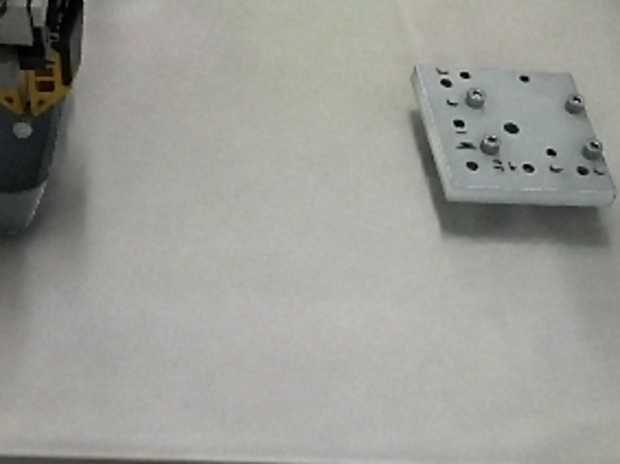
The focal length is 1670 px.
- true distance pixel (58, 167) to the grey metal mounting plate at pixel (511, 130): 0.31m.
- the grey metal mounting plate at pixel (511, 130) camera distance: 1.14m.
- lens-to-pixel (487, 112) distance: 1.14m.
